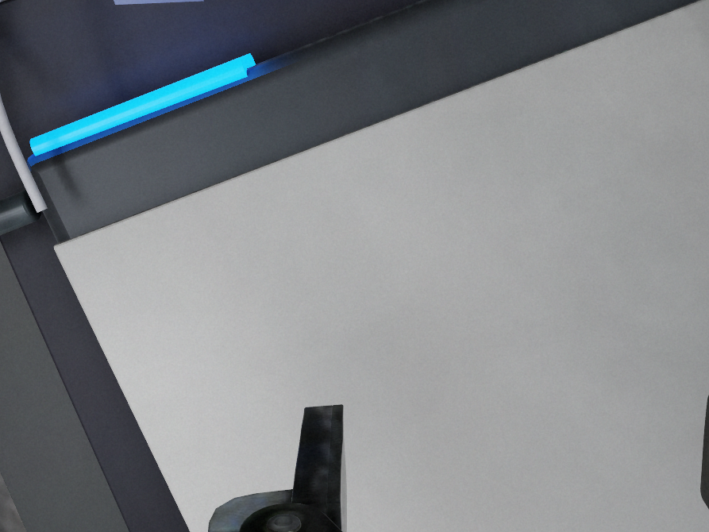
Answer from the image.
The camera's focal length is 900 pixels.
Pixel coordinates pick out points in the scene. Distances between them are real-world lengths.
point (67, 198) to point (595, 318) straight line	16.5 centimetres
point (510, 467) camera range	29.2 centimetres
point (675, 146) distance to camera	26.5 centimetres
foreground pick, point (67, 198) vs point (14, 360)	point (67, 198)
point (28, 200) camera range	28.3 centimetres
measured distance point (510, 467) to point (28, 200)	17.6 centimetres
